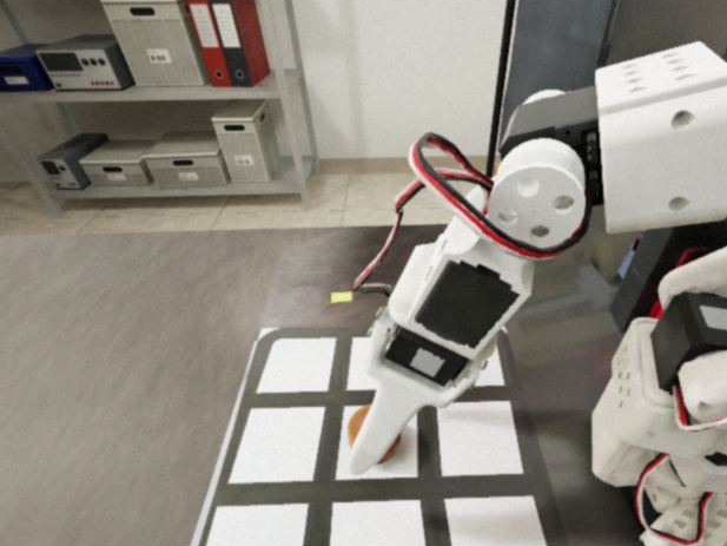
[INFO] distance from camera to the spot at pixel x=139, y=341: 34.1 cm.
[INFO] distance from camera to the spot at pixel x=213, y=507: 22.6 cm.
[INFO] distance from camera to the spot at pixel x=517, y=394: 25.8 cm.
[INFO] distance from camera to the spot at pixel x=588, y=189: 10.3 cm.
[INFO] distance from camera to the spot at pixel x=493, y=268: 11.4 cm.
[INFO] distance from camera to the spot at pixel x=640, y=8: 29.5 cm.
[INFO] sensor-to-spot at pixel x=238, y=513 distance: 22.1 cm.
